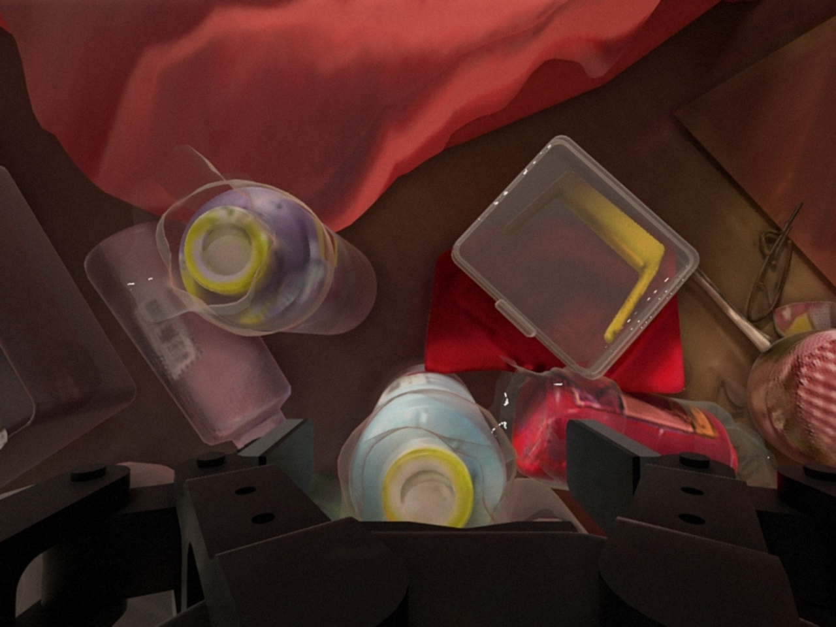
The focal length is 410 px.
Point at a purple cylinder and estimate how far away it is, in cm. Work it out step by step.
Pixel: (192, 262)
Edge pixels: (238, 334), (264, 184)
Apparent span = sqrt((264 - 238)^2 + (334 - 184)^2) = 152 px
Real span ≈ 4.7 cm
Distance = focal length * real span / apparent span = 410 * 4.7 / 152 = 12.7 cm
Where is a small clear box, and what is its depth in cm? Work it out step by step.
Pixel: (532, 245)
Edge pixels: (500, 194), (647, 325)
Apparent span = sqrt((647 - 500)^2 + (325 - 194)^2) = 197 px
Real span ≈ 8.8 cm
Distance = focal length * real span / apparent span = 410 * 8.8 / 197 = 18.3 cm
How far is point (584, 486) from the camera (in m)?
0.108
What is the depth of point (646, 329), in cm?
19.9
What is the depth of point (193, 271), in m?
0.119
